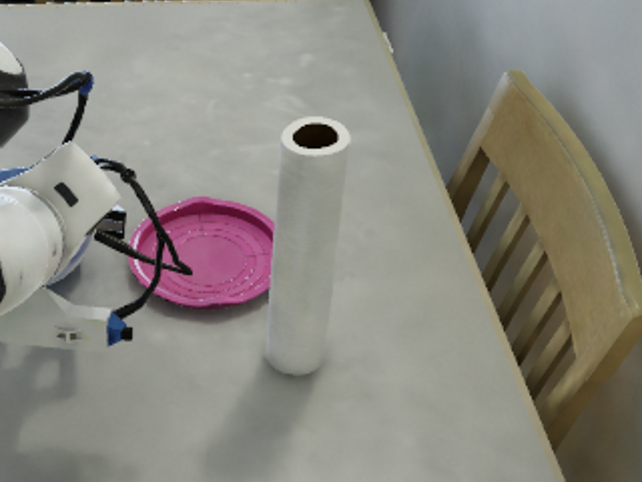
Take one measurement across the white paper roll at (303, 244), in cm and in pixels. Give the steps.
Physical span ≈ 5.9 cm
Endpoints: (273, 241), (336, 249)
Span in the image = √((336 - 273)² + (249 - 241)²) = 64 px
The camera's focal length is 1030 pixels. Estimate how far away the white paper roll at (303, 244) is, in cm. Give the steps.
Distance from the camera = focal length × physical span / span in the image = 1030 × 5.9 / 64 = 95.0 cm
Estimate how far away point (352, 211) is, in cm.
124.5
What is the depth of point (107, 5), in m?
1.534
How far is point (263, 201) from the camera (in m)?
1.245
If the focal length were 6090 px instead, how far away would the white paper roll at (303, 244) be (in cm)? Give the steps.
Distance from the camera = focal length × physical span / span in the image = 6090 × 5.9 / 64 = 561.4 cm
